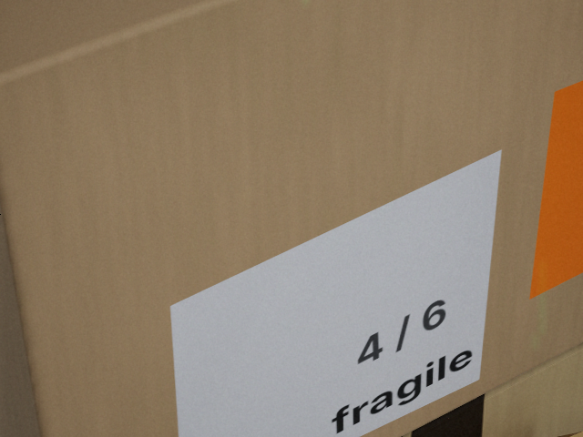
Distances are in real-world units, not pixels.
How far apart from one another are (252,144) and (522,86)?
0.09 metres

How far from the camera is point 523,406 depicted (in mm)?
559

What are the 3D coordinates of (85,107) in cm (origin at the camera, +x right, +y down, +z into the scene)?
(-4.8, -2.6, 37.7)

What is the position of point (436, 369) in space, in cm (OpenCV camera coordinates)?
(4.7, 4.9, 51.8)

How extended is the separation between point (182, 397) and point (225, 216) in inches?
2.39

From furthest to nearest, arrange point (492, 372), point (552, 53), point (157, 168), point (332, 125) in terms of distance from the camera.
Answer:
point (492, 372) > point (552, 53) > point (332, 125) > point (157, 168)

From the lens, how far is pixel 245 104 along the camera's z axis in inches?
15.97

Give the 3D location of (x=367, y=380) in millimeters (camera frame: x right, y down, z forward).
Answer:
(24, 50, 499)

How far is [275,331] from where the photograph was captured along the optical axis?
46.1 centimetres

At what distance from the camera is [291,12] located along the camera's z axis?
39.8cm

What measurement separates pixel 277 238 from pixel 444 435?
0.438ft

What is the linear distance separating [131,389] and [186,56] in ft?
0.34

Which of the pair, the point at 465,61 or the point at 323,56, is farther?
the point at 465,61

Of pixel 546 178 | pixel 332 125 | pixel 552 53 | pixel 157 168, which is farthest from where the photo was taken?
pixel 546 178

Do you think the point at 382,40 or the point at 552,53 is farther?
the point at 552,53

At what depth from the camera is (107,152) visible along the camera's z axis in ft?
1.27

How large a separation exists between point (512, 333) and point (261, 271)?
0.399 feet

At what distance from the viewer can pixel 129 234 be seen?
16.04 inches

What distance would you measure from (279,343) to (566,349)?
13.4 cm

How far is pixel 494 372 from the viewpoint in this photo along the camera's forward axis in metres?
0.54

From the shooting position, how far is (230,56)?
39.4 centimetres

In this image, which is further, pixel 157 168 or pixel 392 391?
pixel 392 391

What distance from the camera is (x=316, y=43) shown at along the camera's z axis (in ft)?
1.34
